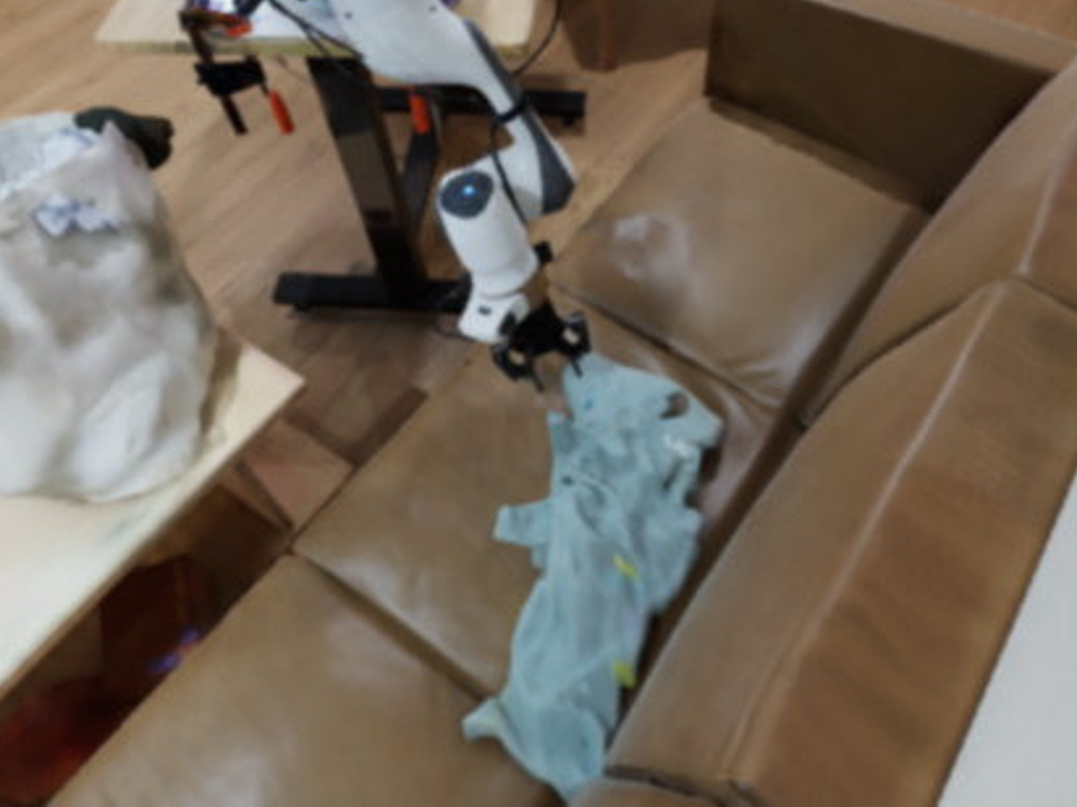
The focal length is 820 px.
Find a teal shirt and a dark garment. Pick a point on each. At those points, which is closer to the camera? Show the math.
Teal shirt: pixel (580, 601), depth ≈ 102.2 cm
Dark garment: pixel (161, 129), depth ≈ 119.6 cm
Comparison: 102.2 < 119.6
Closer: teal shirt
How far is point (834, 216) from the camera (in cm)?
145.0
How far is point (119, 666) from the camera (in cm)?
129.9
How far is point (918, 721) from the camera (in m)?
0.62
